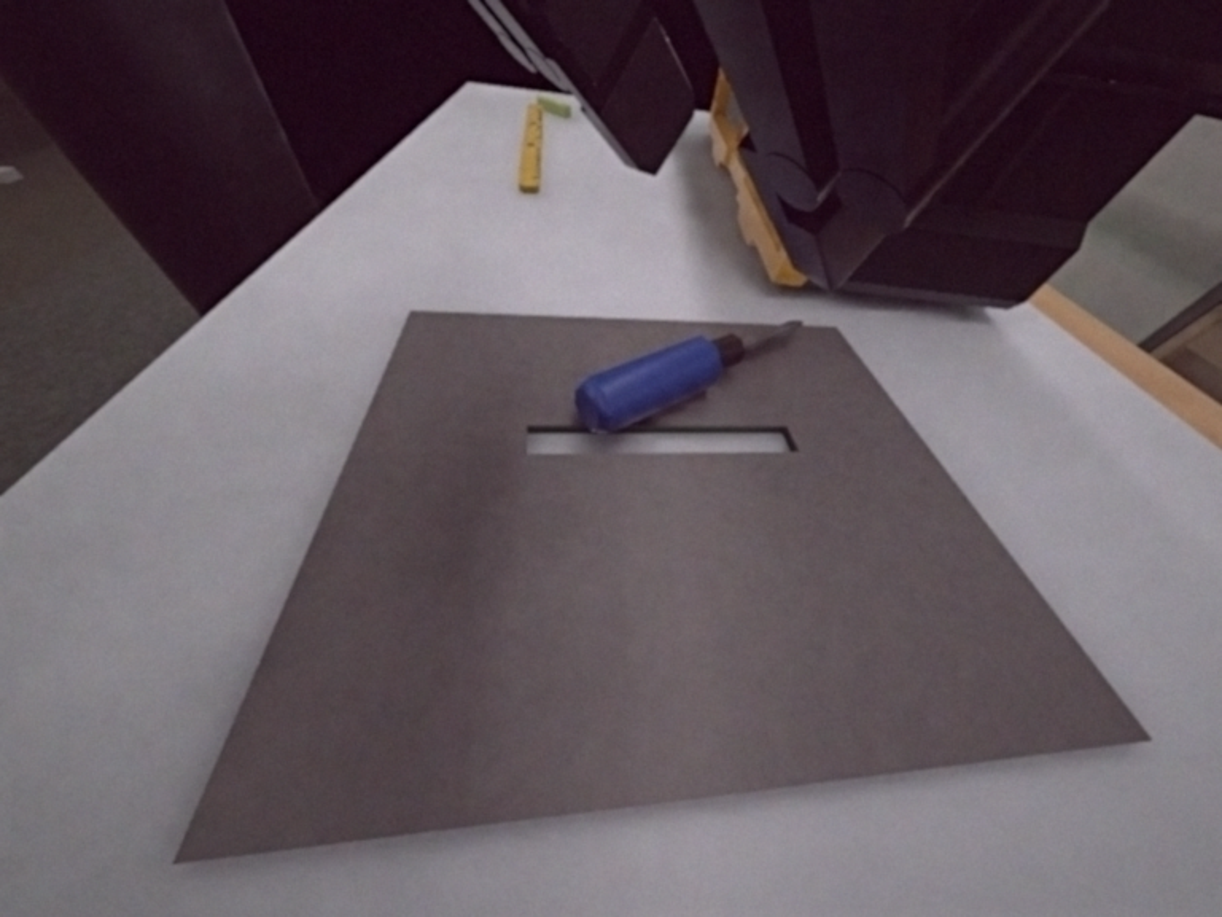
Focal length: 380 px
### Distance of the screwdriver blade from the lens?
It's about 0.164 m away.

### Depth of the rule from the viewer?
Somewhere near 0.369 m.

### Would the screwdriver grip make it through a 0.05 m-wide passage? Yes or no?
yes

### what depth is the screwdriver grip at
0.137 m or so.

